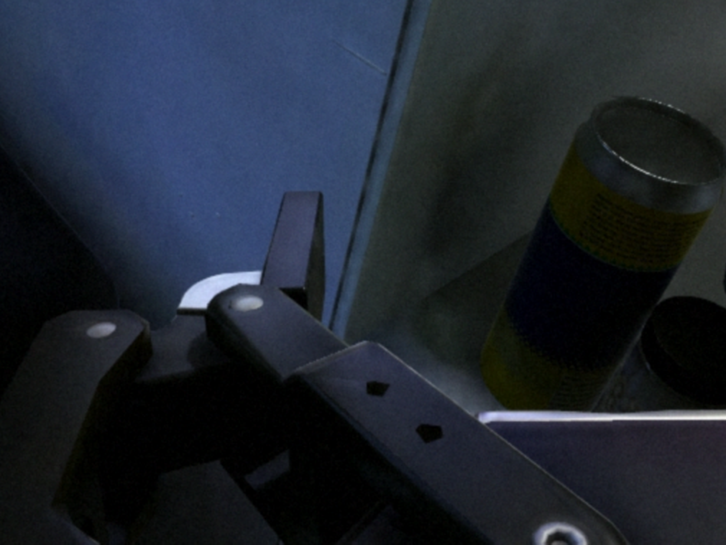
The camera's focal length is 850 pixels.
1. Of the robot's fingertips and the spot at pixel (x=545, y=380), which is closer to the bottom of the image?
The spot at pixel (x=545, y=380) is nearer the bottom of the image than the robot's fingertips.
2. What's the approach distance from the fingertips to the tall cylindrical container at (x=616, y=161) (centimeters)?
I'd say 11.7 centimeters.
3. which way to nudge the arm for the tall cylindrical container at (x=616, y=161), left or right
Easy: right.
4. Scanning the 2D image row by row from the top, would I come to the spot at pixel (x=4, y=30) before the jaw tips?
Yes.
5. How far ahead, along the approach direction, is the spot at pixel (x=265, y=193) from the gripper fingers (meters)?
Roughly 0.201 meters.
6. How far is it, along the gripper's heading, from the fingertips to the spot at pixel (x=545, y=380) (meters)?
Around 0.138 meters forward.
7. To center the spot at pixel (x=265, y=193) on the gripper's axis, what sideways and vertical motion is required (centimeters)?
Move 8.3 centimeters to the left and 8.3 centimeters down.
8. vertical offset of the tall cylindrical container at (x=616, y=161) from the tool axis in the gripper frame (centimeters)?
The gripper should go 3.5 centimeters down.
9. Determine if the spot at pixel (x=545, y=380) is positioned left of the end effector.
No
